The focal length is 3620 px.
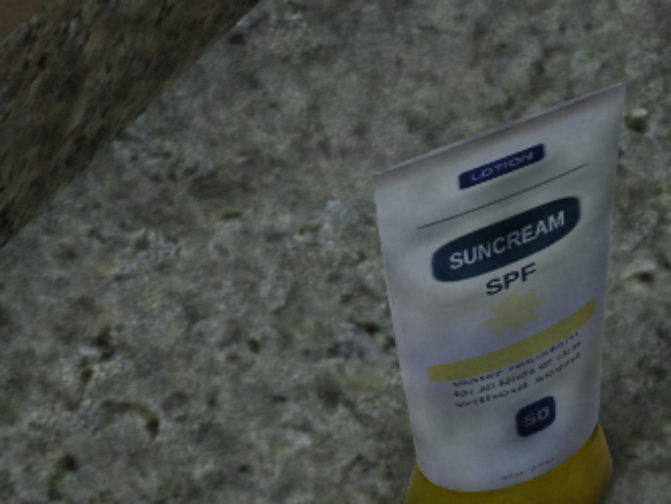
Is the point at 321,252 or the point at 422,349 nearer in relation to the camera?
the point at 422,349

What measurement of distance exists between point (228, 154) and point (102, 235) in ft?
0.138

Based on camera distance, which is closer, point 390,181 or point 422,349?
point 390,181

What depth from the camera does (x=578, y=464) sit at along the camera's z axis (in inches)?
35.69

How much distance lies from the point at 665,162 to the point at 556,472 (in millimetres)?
118

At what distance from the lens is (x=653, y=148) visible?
3.236 feet

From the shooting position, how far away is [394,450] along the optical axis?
939 mm

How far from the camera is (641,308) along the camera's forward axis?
3.149ft

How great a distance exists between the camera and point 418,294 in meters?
0.826

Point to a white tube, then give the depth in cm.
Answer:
(509, 290), 83.5 cm

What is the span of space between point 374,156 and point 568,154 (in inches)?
7.18

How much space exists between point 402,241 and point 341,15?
21.3 cm

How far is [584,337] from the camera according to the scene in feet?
2.848

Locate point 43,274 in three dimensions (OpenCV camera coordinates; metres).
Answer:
(-0.078, 0.006, 0.970)

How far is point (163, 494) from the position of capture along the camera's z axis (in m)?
0.934

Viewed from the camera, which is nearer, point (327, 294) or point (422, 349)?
point (422, 349)

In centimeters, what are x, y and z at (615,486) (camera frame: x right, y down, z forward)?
(7.2, 6.1, 93.2)

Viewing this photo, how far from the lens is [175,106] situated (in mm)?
998
